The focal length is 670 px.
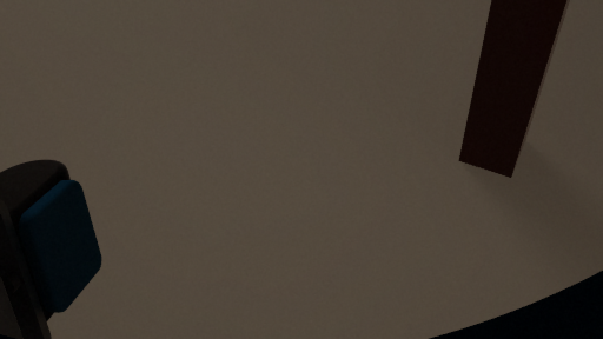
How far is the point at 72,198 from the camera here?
0.131m

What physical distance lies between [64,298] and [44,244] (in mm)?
13

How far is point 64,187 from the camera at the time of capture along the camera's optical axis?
129mm

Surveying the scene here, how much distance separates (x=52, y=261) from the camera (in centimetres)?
12.4

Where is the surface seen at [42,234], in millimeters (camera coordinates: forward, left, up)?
(122, 47, -12)

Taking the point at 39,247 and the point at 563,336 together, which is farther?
the point at 39,247

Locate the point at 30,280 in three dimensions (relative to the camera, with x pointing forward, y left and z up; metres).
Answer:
(0.122, 0.050, -0.020)

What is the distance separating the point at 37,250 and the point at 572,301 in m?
0.118

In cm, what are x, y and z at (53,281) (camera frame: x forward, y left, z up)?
(12.5, 4.6, -2.1)

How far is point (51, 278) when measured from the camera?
0.124 meters

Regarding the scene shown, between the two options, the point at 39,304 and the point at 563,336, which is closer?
the point at 563,336

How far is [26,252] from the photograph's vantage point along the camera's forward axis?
12.1 centimetres

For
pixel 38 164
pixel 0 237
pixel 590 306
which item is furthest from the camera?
pixel 38 164

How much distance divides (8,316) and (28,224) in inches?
0.64

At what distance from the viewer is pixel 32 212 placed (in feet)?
0.396

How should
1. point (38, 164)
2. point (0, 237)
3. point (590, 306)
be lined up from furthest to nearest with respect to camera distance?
1. point (38, 164)
2. point (0, 237)
3. point (590, 306)

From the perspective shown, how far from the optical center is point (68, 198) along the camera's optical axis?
130 millimetres

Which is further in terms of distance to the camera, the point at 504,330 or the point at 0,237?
the point at 0,237

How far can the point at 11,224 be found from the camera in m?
0.118

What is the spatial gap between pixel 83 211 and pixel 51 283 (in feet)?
0.054

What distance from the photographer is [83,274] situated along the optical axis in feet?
0.440
